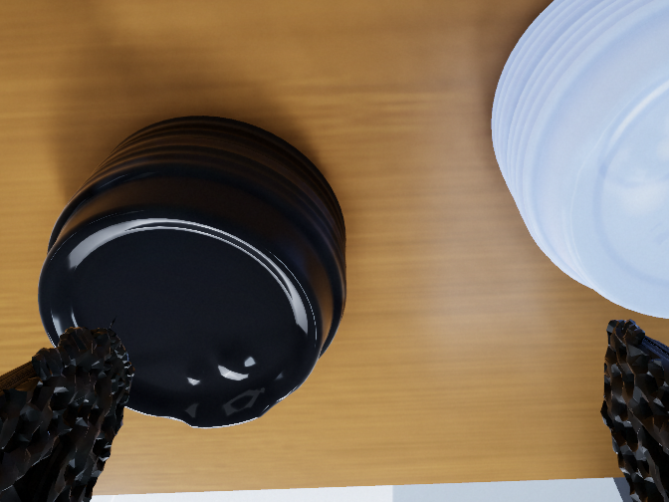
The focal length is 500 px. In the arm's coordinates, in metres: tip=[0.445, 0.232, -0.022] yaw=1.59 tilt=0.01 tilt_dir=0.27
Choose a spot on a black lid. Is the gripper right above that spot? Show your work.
Black lid: at (203, 282)
Going straight down, the gripper lands at: (367, 188)
Error right in the image: about -0.040 m
Error up in the image: about -0.005 m
Image right, in the arm's axes = (cos(yaw), sin(yaw)) = (cos(1.59), sin(1.59)) = (-0.019, 1.000)
Image up, in the arm's axes = (-sin(yaw), cos(yaw)) = (-1.000, -0.019)
Move = error right * image right + error up * image up = -0.040 * (-0.019, 1.000) + (-0.005) * (-1.000, -0.019) = (0.006, -0.040) m
Goal = tip + move = (0.445, 0.232) + (0.006, -0.040) = (0.451, 0.192) m
Distance to move = sqrt(0.006^2 + (-0.040)^2) = 0.040 m
Lined up (within 0.02 m)? 0.040 >= 0.02, so no
